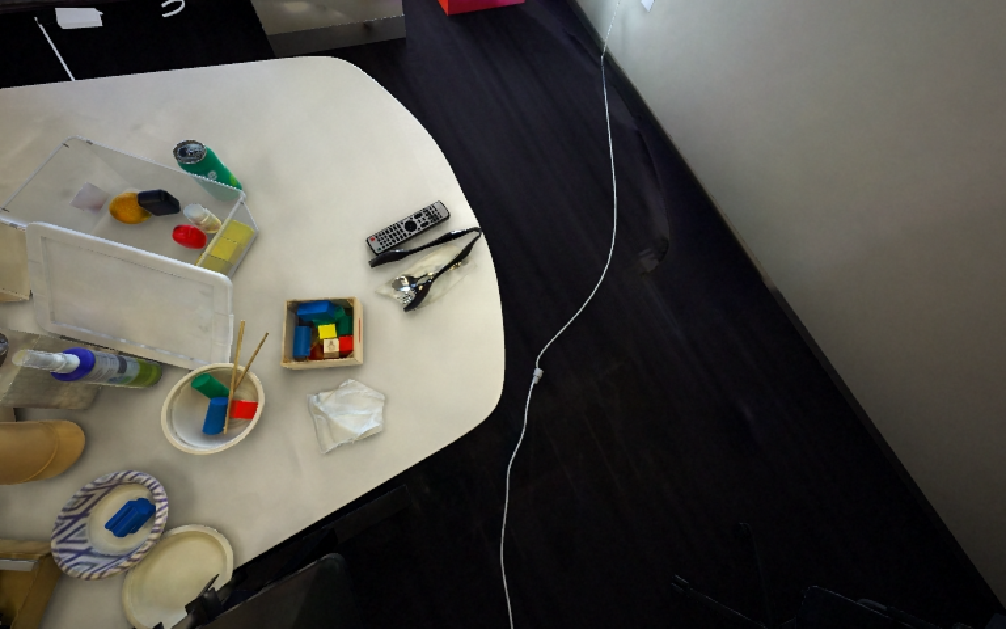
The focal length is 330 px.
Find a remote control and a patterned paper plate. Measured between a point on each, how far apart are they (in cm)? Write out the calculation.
Remote control: pixel (392, 233), depth ≈ 76.1 cm
Patterned paper plate: pixel (80, 518), depth ≈ 52.9 cm
Offset across the image ≈ 67.0 cm
Depth offset = 76.1 − 52.9 = 23.2 cm
Distance = √(offset across the image² + depth offset²) = √(67.0² + 23.2²) = 70.9 cm
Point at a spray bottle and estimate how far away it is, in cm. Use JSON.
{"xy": [79, 361], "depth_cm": 48.6}
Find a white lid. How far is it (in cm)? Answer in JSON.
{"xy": [176, 334], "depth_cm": 60.6}
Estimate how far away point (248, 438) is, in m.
0.616
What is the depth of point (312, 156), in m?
0.806
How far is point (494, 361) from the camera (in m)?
0.741
